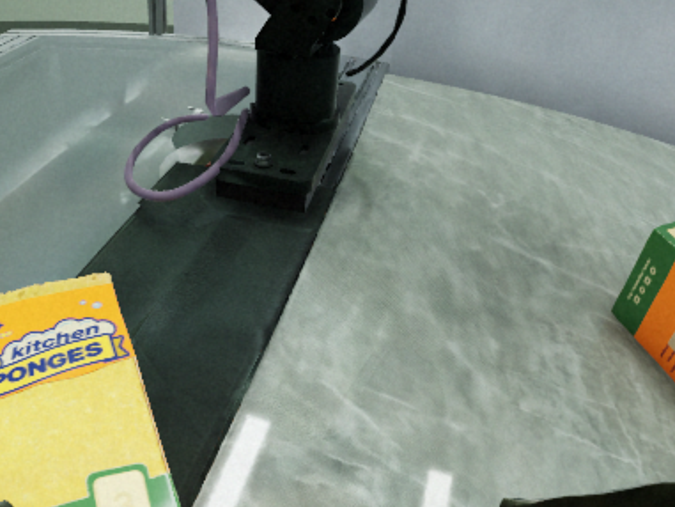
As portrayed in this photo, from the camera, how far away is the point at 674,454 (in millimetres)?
249

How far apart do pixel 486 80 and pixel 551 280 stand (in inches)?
14.95

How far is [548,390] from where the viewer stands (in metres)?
0.277

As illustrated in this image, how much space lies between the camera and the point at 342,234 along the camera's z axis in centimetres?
36.4

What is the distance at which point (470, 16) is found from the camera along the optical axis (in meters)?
0.615

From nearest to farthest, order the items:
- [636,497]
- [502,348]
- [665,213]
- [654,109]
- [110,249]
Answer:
[636,497] → [502,348] → [110,249] → [665,213] → [654,109]

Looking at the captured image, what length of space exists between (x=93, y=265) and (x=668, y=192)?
0.513m

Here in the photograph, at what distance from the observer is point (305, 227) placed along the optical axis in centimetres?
36.5

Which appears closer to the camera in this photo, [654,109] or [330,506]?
[330,506]

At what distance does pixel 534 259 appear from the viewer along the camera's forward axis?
0.369 metres

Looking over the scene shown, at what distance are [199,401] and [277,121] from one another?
233 mm

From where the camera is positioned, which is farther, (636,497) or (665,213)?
(665,213)

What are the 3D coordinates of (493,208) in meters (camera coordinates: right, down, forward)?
(0.119, -0.034, 0.416)

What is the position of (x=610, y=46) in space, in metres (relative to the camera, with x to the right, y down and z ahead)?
(0.331, -0.243, 0.591)

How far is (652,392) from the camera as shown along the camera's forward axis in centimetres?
28.3

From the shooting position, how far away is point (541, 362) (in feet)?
0.960
